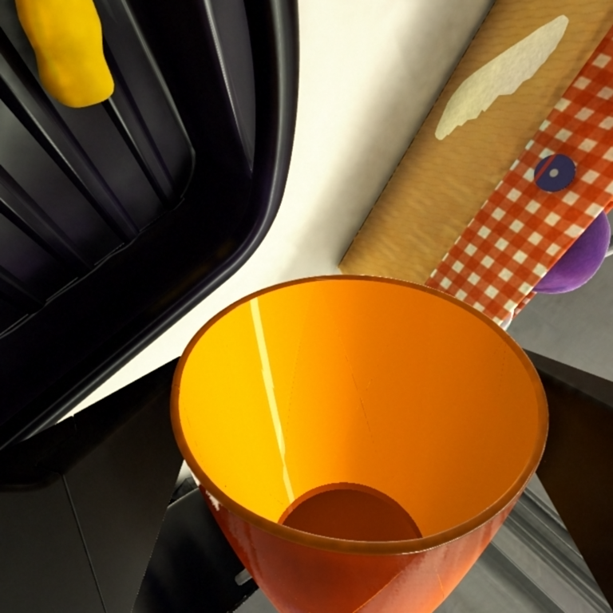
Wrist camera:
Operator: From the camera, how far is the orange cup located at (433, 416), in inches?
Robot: ~5.1 inches
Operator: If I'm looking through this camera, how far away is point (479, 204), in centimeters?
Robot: ~21.8 centimeters
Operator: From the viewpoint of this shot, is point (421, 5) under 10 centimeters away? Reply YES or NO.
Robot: NO
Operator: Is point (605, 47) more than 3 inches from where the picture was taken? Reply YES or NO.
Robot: YES
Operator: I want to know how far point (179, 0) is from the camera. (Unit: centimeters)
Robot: ~8.9 centimeters
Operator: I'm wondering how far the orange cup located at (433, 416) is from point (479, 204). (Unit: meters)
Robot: ~0.132 meters
